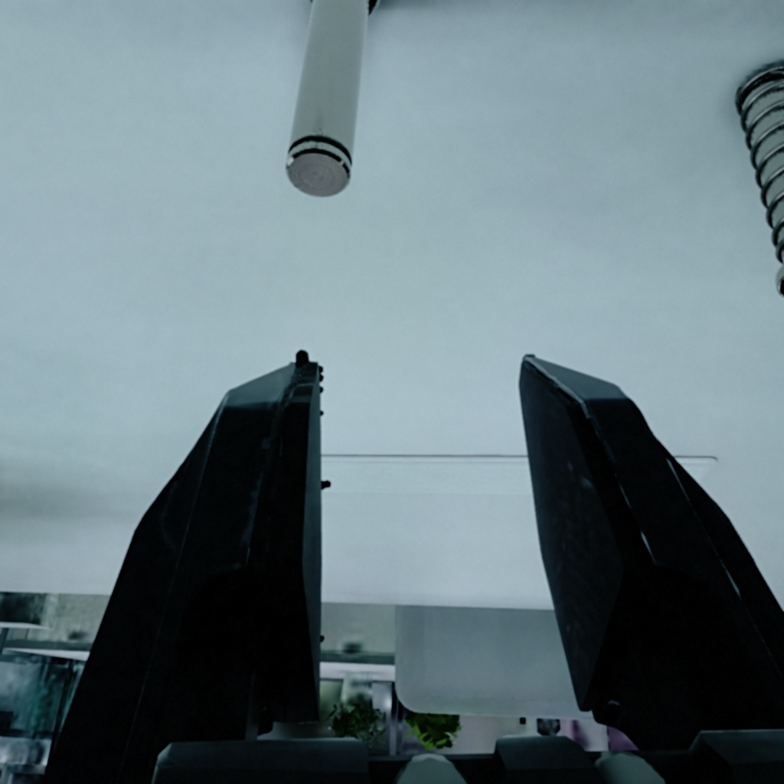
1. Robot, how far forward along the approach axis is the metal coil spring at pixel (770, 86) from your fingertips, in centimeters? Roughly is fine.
7 cm
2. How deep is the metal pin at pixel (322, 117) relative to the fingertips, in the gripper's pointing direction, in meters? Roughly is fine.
0.03 m
